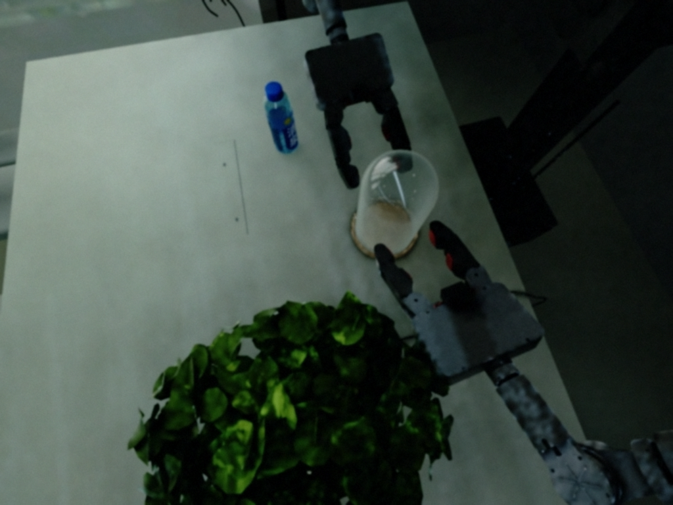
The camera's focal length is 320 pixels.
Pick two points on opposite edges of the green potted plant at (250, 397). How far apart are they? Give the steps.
Real size ≈ 45.6 cm
Edges: (149, 397), (435, 397)
Size in pixels = 435 − 149 = 286 px
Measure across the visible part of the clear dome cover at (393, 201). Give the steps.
Real size ≈ 14.3 cm
Edges: (358, 197), (432, 207)
Size in pixels = √((432 − 358)² + (207 − 197)²) = 75 px
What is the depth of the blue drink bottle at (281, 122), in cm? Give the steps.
Real size ≈ 6.5 cm
Edges: (268, 126), (294, 120)
Size in pixels = √((294 − 268)² + (126 − 120)²) = 27 px
Depth = focal length × real size ÷ size in pixels = 320 × 6.5 ÷ 27 = 77.0 cm
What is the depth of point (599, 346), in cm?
144.7
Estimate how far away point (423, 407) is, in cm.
44.6
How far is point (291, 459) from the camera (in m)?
0.414
